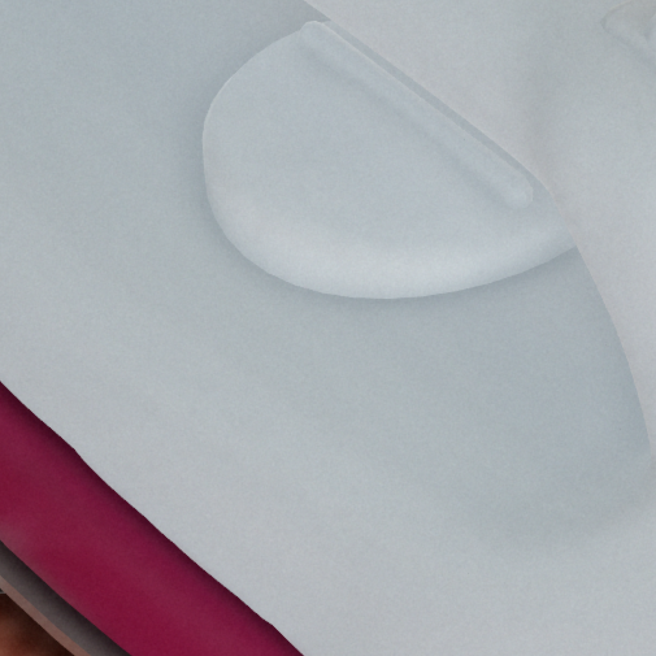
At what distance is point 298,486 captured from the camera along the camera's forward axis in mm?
366

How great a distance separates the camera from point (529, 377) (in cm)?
36.2

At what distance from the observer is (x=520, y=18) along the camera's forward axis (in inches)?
13.37

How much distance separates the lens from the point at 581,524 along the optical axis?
342 millimetres

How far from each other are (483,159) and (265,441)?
0.136 ft

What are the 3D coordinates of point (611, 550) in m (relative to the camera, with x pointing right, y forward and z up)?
(0.029, 0.338, -0.023)

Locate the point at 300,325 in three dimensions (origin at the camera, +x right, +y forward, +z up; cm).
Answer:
(-0.3, 37.6, 0.0)

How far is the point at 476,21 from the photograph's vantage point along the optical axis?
0.343 m

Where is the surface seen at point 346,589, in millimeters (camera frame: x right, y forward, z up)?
(2, 362, -29)

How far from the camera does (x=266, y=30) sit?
1.360 ft

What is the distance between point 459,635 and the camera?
35.0 cm

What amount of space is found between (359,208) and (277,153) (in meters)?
0.014

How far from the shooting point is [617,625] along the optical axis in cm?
33.7

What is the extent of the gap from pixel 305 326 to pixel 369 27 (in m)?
0.038

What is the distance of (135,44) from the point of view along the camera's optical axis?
1.360 ft

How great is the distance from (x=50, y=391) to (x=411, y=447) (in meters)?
0.054
